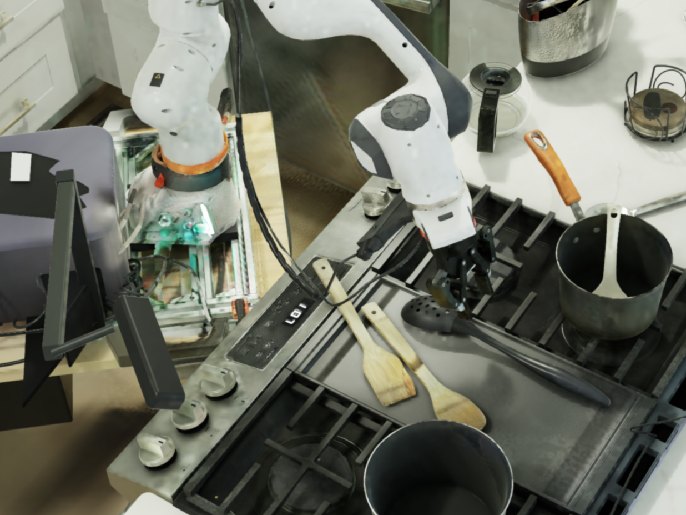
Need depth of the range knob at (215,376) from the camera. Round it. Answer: about 2.2 m
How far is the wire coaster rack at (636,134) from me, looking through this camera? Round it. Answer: about 2.5 m
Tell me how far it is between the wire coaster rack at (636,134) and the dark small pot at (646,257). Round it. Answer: about 0.4 m
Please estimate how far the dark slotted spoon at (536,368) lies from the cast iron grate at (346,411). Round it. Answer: about 0.3 m
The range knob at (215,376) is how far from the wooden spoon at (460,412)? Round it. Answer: about 0.4 m
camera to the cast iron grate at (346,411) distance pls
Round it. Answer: about 2.2 m
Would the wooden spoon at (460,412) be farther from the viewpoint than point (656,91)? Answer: no
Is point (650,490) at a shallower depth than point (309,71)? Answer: yes
